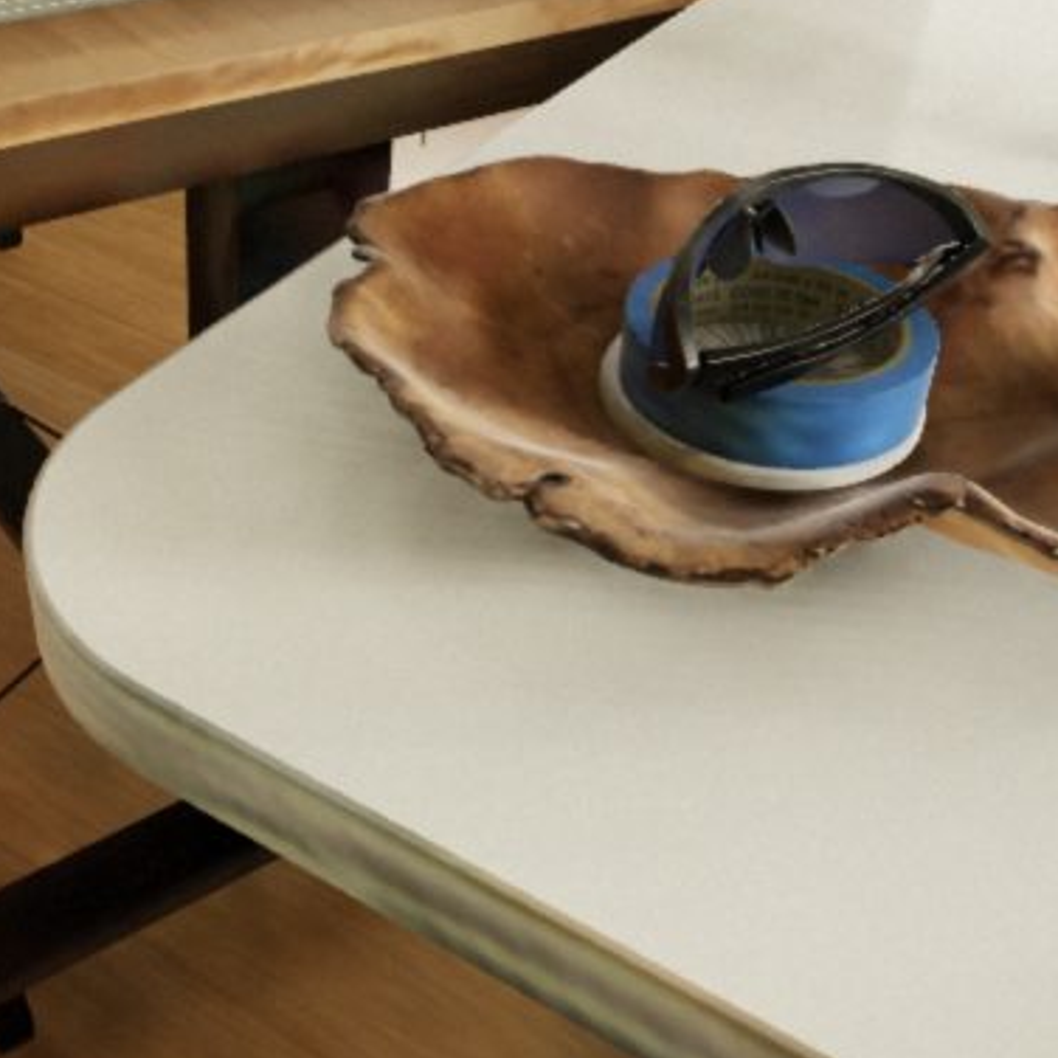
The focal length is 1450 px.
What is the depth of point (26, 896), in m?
1.028
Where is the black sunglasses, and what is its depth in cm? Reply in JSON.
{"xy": [834, 215], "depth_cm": 47.0}
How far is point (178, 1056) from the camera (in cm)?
105.6
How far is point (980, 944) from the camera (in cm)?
32.9
